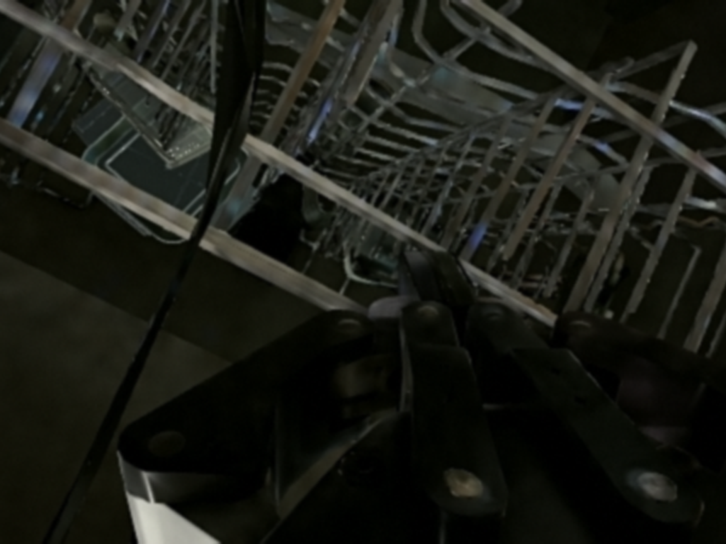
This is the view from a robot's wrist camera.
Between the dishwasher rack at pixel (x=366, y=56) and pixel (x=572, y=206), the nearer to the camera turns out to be the dishwasher rack at pixel (x=366, y=56).
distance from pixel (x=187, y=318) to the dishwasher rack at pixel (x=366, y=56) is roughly 56.1 cm
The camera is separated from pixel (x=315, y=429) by 11.4 cm.
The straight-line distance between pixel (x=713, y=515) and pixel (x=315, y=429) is 6.8 cm.
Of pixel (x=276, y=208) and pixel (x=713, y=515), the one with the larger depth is pixel (x=276, y=208).
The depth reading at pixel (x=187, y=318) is 69.3 cm.
